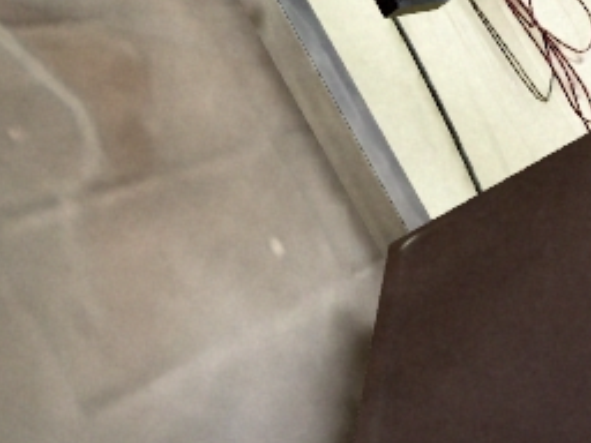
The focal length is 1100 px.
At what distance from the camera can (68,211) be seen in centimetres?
41.8

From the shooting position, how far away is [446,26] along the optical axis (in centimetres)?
102.7

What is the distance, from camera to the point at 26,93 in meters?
0.43

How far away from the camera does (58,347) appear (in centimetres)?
38.3

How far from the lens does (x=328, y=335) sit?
1.661ft

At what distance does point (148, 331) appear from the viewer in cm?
42.0

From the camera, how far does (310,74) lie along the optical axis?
573mm

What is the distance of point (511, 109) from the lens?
3.459ft

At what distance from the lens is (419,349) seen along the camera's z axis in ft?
1.46
